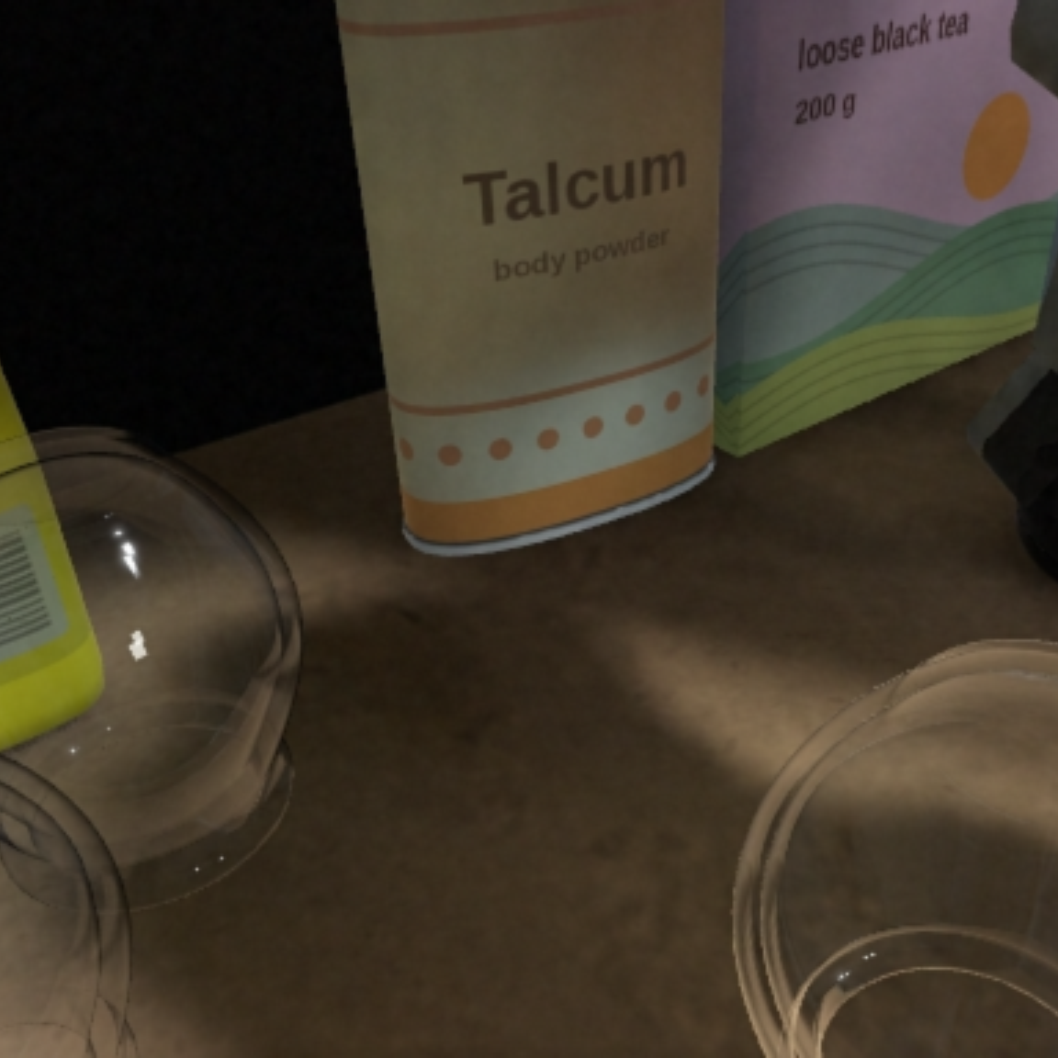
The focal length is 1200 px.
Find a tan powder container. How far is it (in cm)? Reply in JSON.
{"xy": [475, 221], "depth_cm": 29.1}
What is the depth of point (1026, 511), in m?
0.328
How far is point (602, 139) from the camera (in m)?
0.295
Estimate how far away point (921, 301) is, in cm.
41.1
